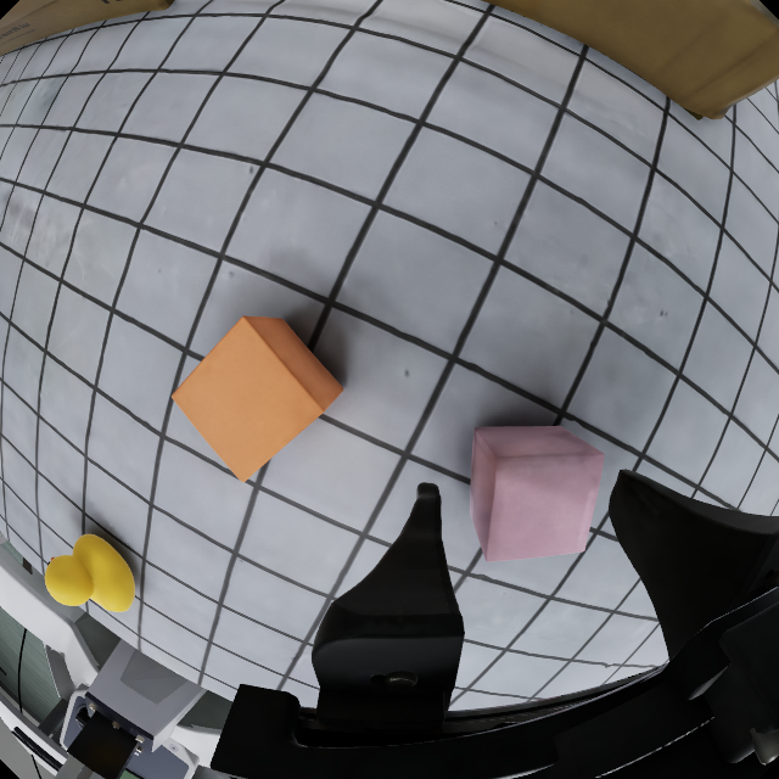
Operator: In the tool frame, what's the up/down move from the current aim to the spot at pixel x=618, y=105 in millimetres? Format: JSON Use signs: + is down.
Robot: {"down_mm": -159}
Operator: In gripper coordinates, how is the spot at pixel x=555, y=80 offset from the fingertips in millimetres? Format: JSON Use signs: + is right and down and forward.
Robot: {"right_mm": 20, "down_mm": -164, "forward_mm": 41}
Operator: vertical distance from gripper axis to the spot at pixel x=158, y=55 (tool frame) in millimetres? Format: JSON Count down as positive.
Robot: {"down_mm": -205}
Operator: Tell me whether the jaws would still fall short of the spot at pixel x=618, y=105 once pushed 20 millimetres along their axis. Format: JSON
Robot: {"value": true}
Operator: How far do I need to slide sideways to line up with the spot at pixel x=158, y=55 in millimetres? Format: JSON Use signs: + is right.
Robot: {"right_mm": -170}
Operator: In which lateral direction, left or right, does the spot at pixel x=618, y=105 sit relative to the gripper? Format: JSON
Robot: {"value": "right"}
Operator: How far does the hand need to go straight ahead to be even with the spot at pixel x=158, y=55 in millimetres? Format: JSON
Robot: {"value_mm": 48}
